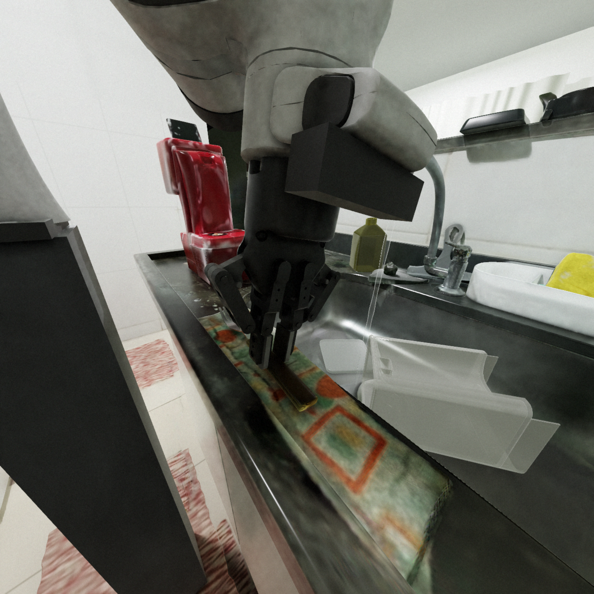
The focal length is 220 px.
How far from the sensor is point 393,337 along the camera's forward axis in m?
0.50

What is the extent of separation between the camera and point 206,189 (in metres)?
0.44

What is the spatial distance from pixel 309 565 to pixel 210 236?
0.45 meters

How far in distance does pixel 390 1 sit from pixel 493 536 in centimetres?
30.9

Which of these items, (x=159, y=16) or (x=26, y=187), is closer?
(x=159, y=16)

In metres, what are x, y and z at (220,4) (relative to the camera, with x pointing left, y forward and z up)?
(0.040, 0.112, 0.152)

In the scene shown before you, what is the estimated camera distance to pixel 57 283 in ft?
0.82

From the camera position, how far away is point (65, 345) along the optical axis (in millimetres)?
272

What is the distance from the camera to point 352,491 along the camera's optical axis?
5.26 inches

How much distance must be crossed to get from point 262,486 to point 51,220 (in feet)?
1.15

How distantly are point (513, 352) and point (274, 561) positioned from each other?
0.48 meters

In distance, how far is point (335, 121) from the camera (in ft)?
0.32

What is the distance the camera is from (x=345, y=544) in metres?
0.10

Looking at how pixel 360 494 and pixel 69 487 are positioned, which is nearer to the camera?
pixel 360 494

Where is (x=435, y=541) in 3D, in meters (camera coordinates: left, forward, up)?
(-0.076, 0.118, -0.134)

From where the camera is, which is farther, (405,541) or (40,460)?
(40,460)

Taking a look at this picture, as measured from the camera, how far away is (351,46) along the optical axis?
0.384ft
